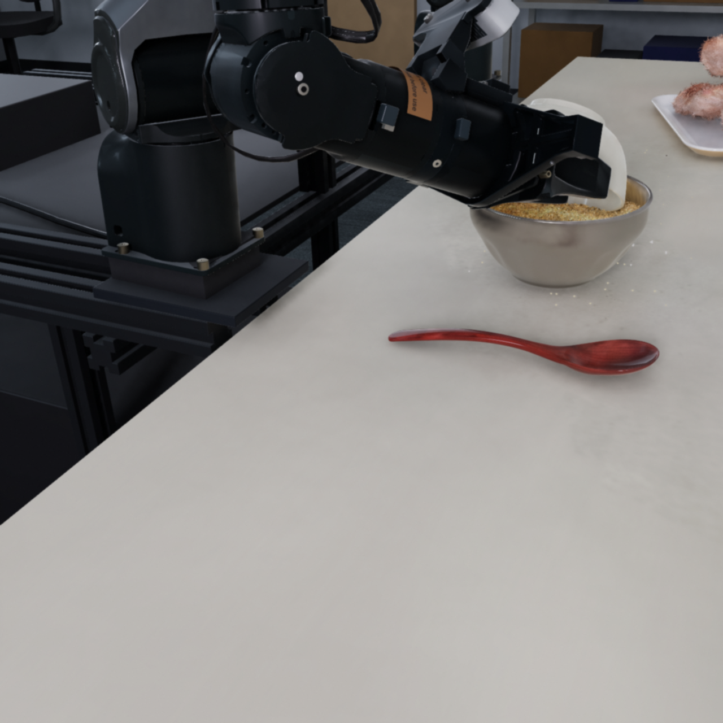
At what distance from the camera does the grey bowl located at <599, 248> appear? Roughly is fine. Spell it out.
sixty-two centimetres
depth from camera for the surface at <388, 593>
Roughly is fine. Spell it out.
forty centimetres
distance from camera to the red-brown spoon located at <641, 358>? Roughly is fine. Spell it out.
fifty-five centimetres
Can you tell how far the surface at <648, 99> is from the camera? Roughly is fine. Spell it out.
one hundred twenty centimetres
